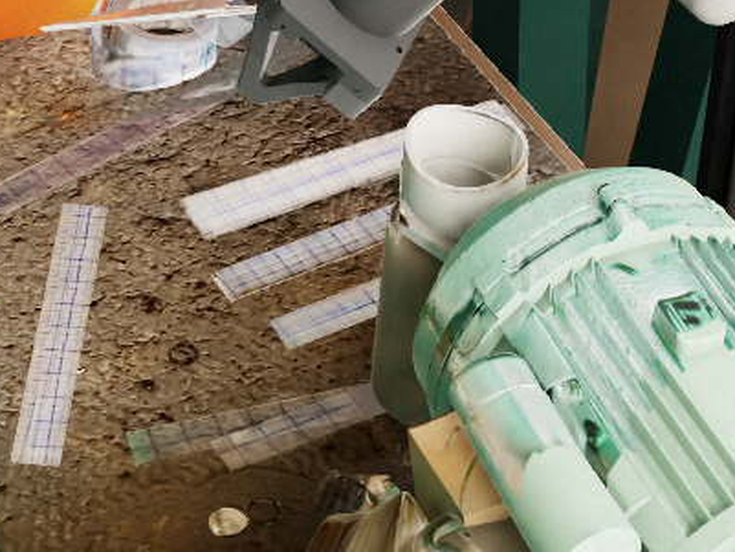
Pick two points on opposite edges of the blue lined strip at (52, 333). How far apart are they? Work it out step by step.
Real span: about 2.9 cm
Opposite edges: (36, 330), (83, 339)
Span in the image = sqrt((83 - 36)^2 + (339 - 330)^2) = 48 px
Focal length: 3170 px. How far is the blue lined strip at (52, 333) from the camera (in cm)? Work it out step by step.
Depth = focal length * real span / span in the image = 3170 * 2.9 / 48 = 191.5 cm
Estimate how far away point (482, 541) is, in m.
1.59
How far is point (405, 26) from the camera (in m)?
1.48
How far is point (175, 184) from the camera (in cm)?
199.5
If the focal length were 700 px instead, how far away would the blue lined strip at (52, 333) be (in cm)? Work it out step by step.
Depth = focal length * real span / span in the image = 700 * 2.9 / 48 = 42.3 cm
